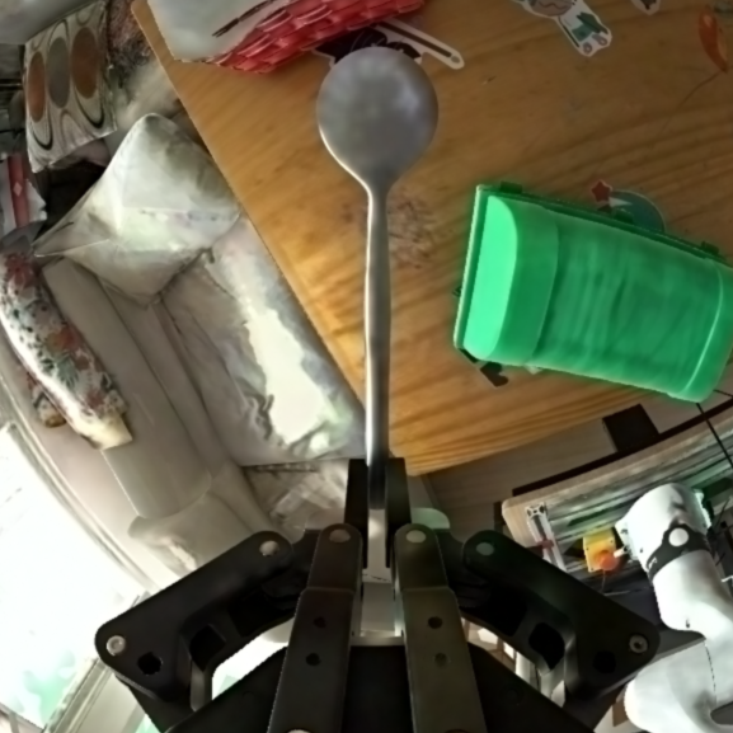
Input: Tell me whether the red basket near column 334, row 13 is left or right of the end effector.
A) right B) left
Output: B
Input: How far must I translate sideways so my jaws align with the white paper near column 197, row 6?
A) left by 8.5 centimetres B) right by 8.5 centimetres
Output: A
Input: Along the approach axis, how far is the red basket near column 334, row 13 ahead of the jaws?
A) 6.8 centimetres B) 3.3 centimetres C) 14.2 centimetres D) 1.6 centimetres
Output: A
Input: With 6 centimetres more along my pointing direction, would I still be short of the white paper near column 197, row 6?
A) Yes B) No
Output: B
